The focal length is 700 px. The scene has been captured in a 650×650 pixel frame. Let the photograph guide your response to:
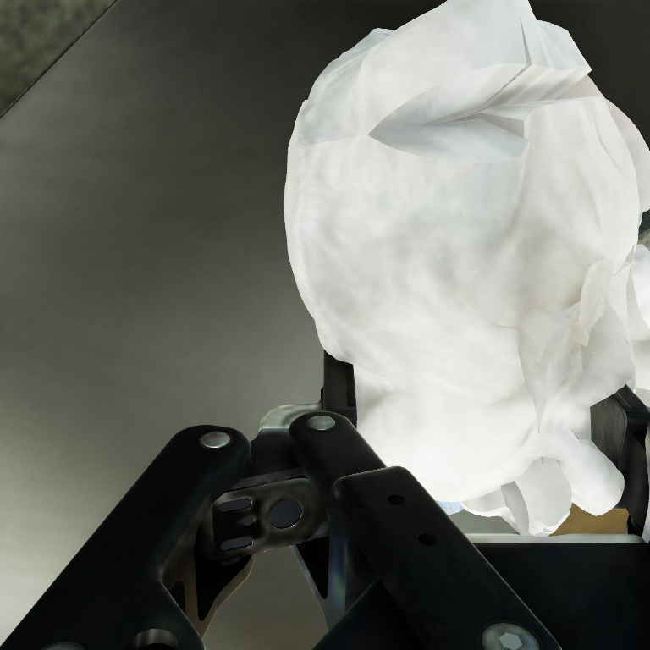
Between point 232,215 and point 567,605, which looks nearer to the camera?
point 567,605

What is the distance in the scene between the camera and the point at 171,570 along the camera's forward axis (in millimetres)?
96

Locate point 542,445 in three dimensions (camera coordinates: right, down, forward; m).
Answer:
(0.044, 0.024, 0.140)

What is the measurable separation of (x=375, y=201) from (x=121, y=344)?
18.9 cm

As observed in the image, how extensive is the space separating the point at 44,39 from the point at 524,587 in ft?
3.168

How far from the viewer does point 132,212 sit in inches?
11.07

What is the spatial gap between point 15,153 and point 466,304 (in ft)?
0.631

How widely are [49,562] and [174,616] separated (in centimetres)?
26.6

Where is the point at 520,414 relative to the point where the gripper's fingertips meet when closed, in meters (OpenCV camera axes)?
(0.008, 0.006, -0.032)

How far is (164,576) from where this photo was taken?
9.4 centimetres

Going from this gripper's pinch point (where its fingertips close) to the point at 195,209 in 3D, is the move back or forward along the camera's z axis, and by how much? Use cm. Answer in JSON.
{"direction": "forward", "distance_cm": 11.6}

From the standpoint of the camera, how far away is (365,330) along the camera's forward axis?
0.150 metres

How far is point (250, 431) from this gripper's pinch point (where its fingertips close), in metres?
0.178

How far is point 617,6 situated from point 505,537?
31.9cm

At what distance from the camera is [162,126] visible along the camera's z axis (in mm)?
275

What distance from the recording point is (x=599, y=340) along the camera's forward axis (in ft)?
0.469

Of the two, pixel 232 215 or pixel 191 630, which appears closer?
pixel 191 630

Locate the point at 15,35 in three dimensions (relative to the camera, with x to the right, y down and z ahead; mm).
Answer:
(-385, -361, 872)

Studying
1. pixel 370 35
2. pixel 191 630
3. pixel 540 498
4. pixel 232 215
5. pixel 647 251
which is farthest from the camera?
pixel 232 215

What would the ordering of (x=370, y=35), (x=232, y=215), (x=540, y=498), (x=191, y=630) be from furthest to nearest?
(x=232, y=215) → (x=370, y=35) → (x=540, y=498) → (x=191, y=630)

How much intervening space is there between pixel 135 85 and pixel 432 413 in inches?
7.36

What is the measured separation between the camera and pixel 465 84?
13.0 cm

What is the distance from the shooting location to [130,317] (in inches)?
11.59

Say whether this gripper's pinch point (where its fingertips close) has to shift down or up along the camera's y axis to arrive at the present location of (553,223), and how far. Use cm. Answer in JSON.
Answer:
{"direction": "up", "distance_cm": 3.3}

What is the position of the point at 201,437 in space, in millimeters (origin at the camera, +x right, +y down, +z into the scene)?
(-21, 19, 120)

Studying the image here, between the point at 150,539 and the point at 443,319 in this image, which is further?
the point at 443,319

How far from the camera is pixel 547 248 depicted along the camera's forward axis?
0.475 feet
